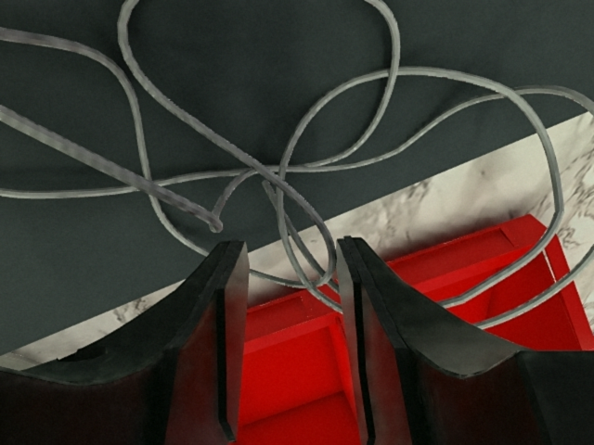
does the thin white cable located at (311, 286) exceed 30 centimetres in distance from the camera
Answer:
No
Ranking point (292, 130) and point (22, 99) by distance from the camera, which comes out farther?
Answer:
Point (292, 130)
From where the camera stands, is point (487, 212) or point (128, 443) closer?
Answer:
Point (128, 443)
How far is point (258, 8) located from the thin white cable located at (311, 286) (centimetres)? Round it.
Answer:
8 centimetres
Looking at this photo, what's the depth of point (258, 8) (centimetres)? Round it.
Answer:
13 centimetres
From where this photo was taken, how far away is point (106, 237) (centimetres)? Round it.
Answer:
17 centimetres
